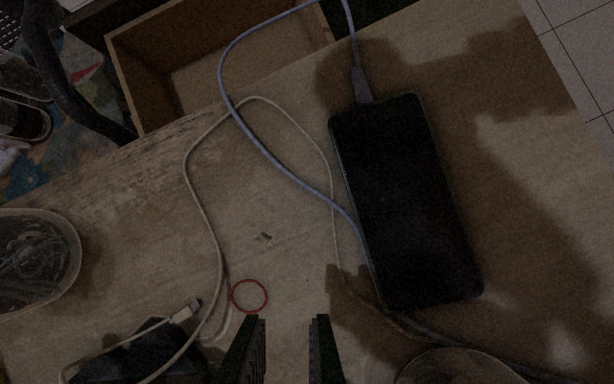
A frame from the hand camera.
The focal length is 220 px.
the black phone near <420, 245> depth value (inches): 6.8
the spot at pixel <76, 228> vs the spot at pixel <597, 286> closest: spot at pixel <597, 286>
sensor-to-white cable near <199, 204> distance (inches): 7.9
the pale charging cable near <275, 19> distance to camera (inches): 9.6
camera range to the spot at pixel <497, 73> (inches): 7.2
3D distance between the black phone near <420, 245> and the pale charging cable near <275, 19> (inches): 10.6
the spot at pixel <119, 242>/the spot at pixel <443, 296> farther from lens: spot at pixel <119, 242>
